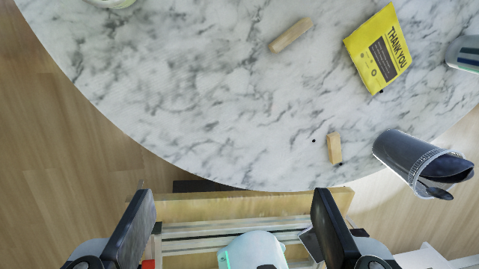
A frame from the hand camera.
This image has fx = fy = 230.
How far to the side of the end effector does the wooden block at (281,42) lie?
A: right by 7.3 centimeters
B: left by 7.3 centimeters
A: right by 7.3 centimeters
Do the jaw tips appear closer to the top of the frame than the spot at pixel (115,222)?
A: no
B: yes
B: yes
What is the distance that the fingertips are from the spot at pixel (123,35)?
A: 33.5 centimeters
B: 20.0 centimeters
A: 33.5 centimeters
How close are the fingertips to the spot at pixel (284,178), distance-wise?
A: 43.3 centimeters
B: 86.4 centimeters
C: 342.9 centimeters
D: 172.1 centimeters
A: 43.3 centimeters
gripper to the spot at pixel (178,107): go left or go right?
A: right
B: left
B: left
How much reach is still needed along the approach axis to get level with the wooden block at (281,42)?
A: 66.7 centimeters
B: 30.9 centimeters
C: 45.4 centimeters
B: 30.9 centimeters
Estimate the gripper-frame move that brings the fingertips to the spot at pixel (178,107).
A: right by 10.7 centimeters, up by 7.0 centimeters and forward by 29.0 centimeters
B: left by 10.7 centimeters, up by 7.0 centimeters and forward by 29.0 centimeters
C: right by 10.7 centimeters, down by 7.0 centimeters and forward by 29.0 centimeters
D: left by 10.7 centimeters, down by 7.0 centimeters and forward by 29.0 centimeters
D: left by 10.7 centimeters, down by 7.0 centimeters and forward by 29.0 centimeters
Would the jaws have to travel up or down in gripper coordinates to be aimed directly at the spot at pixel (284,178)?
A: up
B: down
B: down
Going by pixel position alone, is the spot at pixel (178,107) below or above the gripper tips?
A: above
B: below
A: above
